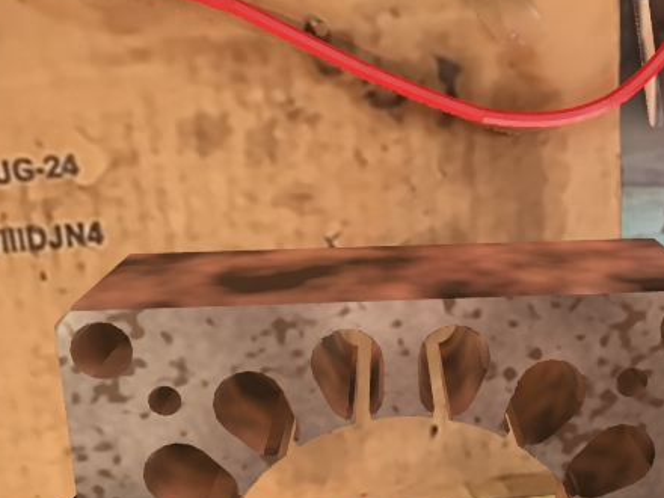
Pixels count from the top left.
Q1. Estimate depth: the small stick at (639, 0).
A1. 18.2 cm

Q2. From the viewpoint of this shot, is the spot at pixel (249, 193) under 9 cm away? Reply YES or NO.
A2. NO

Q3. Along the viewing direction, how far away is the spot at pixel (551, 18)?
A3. 18.7 cm

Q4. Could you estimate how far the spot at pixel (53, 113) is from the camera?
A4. 20.4 cm

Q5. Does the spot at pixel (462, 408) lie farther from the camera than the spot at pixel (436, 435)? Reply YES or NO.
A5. NO

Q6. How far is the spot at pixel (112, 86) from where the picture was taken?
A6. 20.0 cm

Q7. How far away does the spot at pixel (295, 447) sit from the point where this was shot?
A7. 22.9 cm

